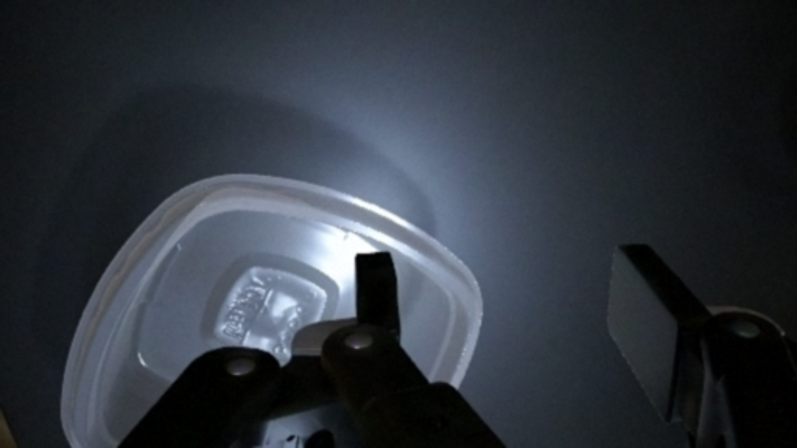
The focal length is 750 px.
* **alignment offset from the gripper's centerline to the spot at pixel (91, 39):** 14cm to the left, then 3cm up
* **lateral move to align with the spot at pixel (374, 195):** 2cm to the left
* **the spot at pixel (782, 136) forward offset from the fingertips along the approach axis:** 25cm
